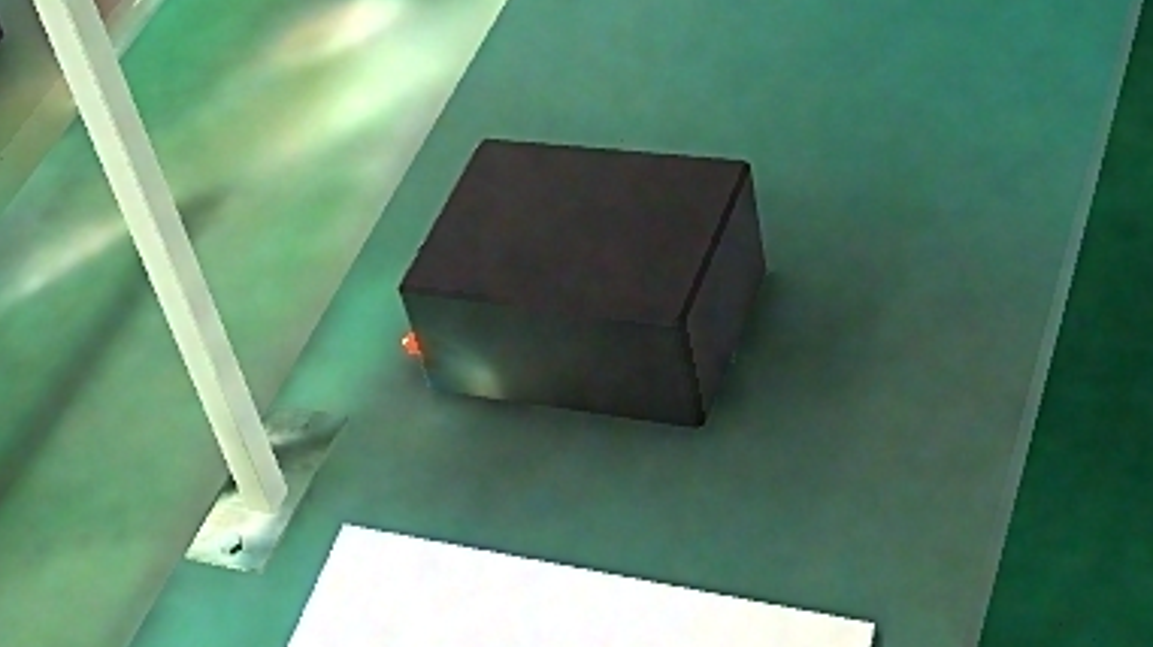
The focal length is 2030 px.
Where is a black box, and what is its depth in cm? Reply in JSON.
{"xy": [661, 252], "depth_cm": 98.2}
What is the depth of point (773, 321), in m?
1.035
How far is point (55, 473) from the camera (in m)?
1.095
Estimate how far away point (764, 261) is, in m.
1.055
